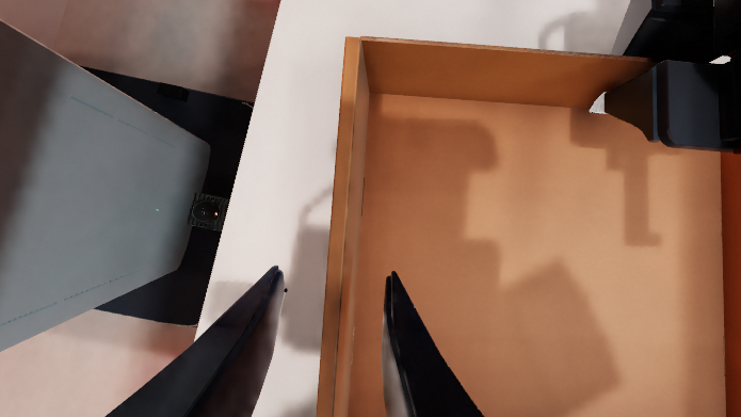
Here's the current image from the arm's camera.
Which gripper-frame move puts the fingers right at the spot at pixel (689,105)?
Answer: Right by 11 cm / up by 5 cm / forward by 3 cm.
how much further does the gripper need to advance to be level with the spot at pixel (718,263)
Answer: Around 6 cm.
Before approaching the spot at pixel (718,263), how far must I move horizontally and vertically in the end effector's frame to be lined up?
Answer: Right by 19 cm / down by 5 cm.
